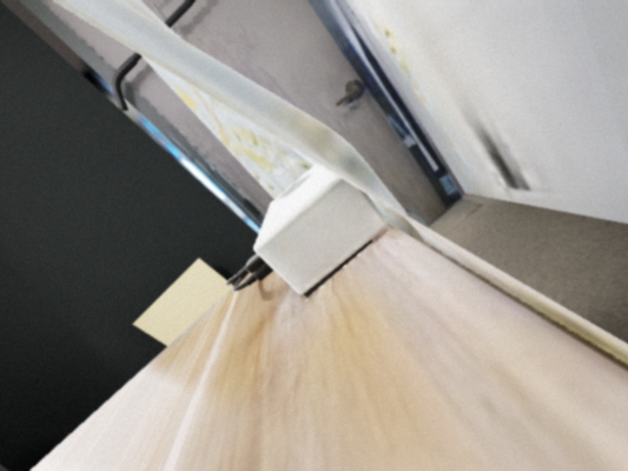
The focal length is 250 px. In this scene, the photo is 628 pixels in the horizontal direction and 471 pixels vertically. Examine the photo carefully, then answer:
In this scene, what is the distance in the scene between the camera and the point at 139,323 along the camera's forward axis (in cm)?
148.5

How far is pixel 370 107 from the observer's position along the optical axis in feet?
4.567

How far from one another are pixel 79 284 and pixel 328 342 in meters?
1.920

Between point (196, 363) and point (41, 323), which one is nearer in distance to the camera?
point (196, 363)

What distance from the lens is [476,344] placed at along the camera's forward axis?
0.218ft

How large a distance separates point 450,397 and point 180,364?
25.6cm

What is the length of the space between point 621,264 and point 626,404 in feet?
3.880

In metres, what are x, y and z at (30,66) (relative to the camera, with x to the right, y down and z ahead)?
(-1.256, -0.753, 1.183)

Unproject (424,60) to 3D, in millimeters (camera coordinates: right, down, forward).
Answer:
(502, -780, 1073)

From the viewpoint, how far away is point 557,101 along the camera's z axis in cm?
72.6

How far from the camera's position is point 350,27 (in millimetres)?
1264

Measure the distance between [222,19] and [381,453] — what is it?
64.89 inches

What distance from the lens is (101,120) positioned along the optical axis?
1.268 m

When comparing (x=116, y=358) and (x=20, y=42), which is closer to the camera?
(x=20, y=42)

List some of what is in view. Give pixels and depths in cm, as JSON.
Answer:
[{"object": "white box", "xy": [337, 224], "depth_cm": 14.3}]

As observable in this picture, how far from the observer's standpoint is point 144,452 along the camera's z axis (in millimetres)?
163

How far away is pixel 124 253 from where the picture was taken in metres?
1.462

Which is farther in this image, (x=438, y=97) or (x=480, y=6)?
(x=438, y=97)
